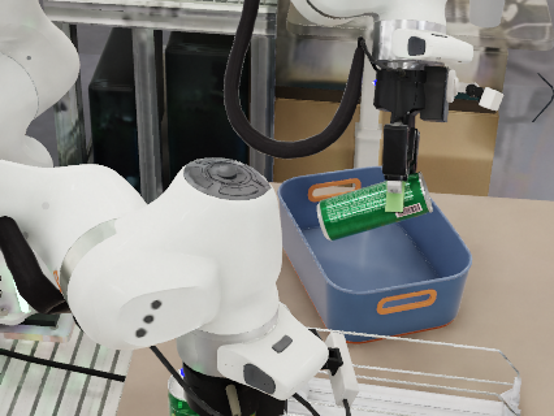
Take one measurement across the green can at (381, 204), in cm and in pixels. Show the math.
Physical size ~ 13.4 cm
Edges: (320, 222), (427, 191)
Size in the image = sqrt((427 - 320)**2 + (222 - 191)**2) = 111 px
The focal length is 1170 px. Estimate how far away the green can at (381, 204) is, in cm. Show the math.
Distance = focal length * physical size / size in the image = 1170 * 13.4 / 111 = 141.2 cm
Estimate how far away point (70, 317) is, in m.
1.72
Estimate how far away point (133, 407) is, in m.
1.39
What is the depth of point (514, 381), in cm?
140.0
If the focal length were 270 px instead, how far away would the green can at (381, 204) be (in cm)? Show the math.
Distance = focal length * physical size / size in the image = 270 * 13.4 / 111 = 32.6 cm
